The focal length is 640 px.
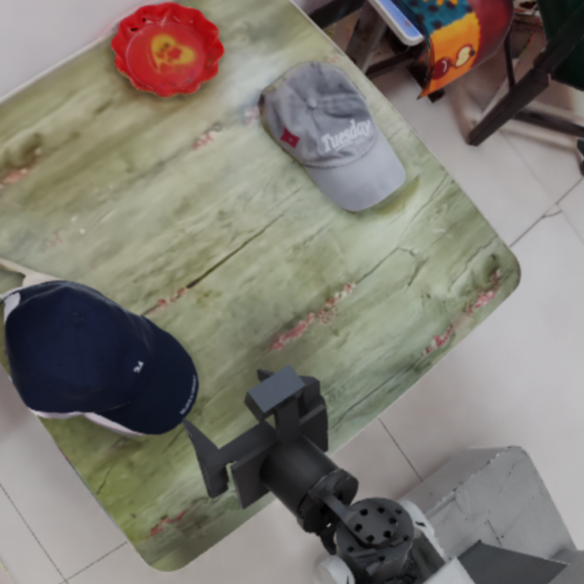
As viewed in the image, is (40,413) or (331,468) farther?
(40,413)

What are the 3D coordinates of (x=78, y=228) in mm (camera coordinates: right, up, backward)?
(-333, 101, -963)

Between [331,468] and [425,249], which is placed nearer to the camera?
[331,468]

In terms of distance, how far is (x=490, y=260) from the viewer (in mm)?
1105

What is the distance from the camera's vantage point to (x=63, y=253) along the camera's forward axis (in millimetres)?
948

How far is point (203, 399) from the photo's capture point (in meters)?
0.945

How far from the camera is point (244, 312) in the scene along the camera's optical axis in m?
0.989

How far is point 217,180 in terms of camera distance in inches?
40.55

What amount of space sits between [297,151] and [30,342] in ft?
1.750

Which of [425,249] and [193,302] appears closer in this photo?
[193,302]

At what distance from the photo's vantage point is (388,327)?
1035mm

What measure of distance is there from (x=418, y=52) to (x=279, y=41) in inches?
26.36

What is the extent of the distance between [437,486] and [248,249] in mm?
692

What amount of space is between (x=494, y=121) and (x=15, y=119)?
117.1 centimetres

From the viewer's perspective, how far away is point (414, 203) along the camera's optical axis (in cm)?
109.7

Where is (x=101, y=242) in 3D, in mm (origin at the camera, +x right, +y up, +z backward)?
(-295, 77, -965)

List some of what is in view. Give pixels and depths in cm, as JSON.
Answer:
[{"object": "grey cap", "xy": [341, 142], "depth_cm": 104.3}, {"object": "navy blue cap", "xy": [153, 380], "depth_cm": 85.9}, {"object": "red fluted dish", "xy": [181, 63], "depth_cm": 106.5}]

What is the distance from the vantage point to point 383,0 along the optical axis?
127.8cm
